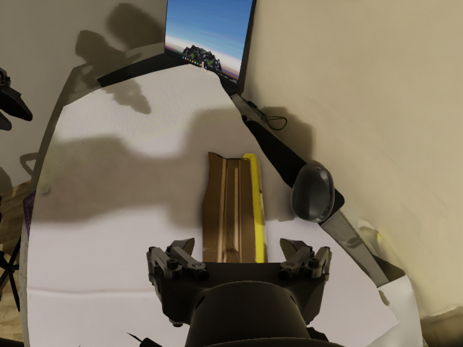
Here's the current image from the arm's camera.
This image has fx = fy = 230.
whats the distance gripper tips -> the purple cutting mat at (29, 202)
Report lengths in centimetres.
35.9
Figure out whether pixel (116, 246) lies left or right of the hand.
left
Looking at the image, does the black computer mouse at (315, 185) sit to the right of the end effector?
Yes
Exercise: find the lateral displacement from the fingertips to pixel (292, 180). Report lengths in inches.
right 3.2
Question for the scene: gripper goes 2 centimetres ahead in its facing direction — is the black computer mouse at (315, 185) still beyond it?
Yes
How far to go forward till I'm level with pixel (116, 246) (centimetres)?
2.0
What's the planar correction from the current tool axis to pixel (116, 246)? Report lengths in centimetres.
left 14.9, down 2.2
